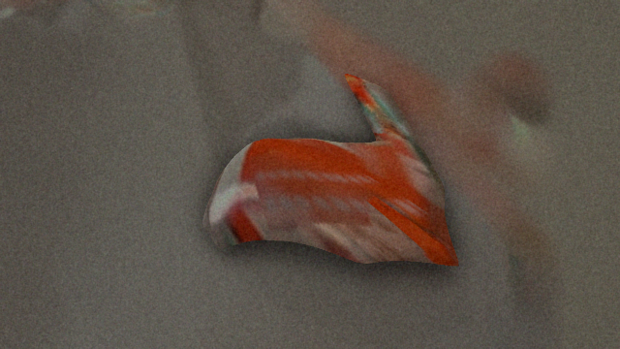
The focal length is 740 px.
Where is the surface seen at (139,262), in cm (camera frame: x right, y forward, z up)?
(-6.6, 28.8, -3.4)

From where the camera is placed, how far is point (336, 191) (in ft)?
0.916

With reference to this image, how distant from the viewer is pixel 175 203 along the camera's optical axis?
29.8 centimetres

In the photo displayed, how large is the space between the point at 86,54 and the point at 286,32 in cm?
8.8

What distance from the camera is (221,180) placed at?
0.289 metres

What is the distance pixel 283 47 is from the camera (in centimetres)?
33.1

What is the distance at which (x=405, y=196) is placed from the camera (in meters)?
0.289

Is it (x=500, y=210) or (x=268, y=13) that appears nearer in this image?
(x=500, y=210)

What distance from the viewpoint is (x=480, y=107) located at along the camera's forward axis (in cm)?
32.4

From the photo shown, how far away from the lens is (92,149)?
12.04 inches

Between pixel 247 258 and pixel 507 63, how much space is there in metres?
0.146

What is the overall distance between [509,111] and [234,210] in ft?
0.423

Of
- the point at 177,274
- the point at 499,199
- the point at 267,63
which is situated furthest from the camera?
the point at 267,63

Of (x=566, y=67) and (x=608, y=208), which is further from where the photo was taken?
(x=566, y=67)

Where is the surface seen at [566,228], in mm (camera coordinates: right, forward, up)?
(105, 303, -22)

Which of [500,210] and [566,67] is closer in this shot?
[500,210]

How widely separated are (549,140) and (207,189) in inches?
5.79

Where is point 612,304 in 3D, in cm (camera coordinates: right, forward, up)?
(11.9, 29.1, -5.1)

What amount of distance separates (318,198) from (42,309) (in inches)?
4.39

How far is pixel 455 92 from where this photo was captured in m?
0.326

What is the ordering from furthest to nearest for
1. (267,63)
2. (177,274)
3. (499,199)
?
(267,63) > (499,199) > (177,274)

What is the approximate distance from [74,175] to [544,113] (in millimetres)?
201

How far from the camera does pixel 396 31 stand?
0.338 m
